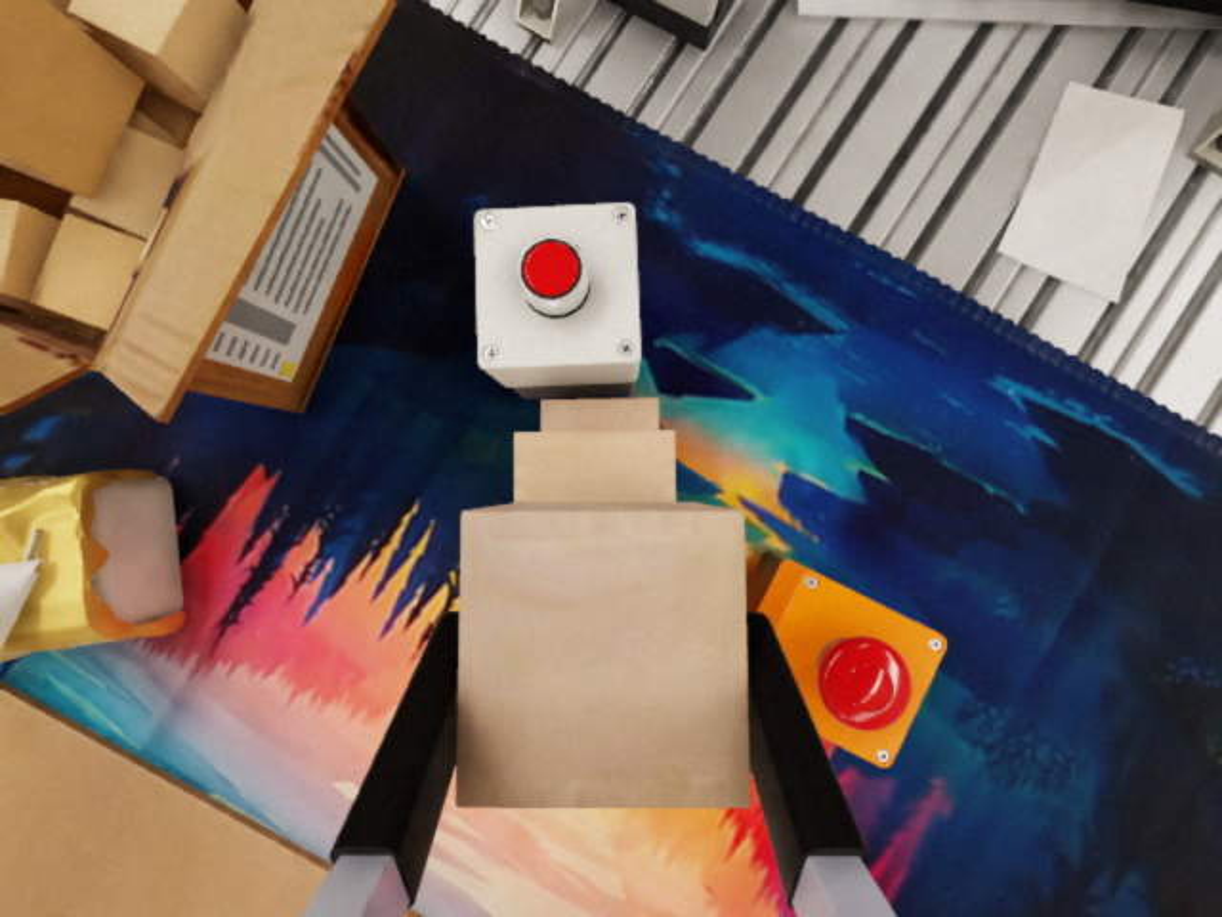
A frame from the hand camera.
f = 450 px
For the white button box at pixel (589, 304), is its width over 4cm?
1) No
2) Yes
2
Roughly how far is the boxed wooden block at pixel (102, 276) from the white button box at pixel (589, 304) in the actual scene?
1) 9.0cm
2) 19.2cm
2
